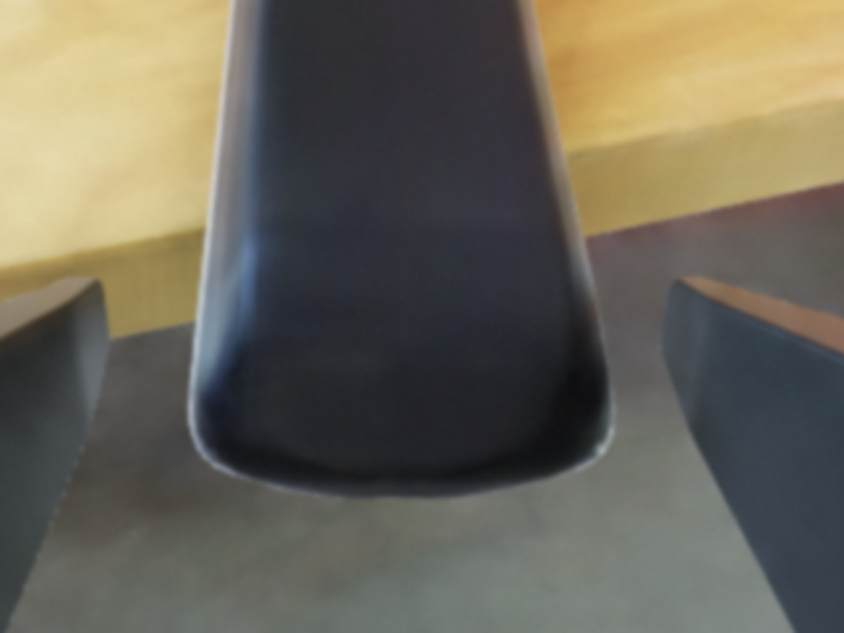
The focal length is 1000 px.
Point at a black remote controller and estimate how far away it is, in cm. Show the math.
Pixel: (385, 100)
Edge pixels: (217, 120), (556, 120)
Apparent size = 556 - 217 = 339 px
Actual size ≈ 4.5 cm
Distance = focal length × actual size / apparent size = 1000 × 4.5 / 339 = 13.3 cm
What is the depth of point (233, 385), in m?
0.108
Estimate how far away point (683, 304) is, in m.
0.121
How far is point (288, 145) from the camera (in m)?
0.119
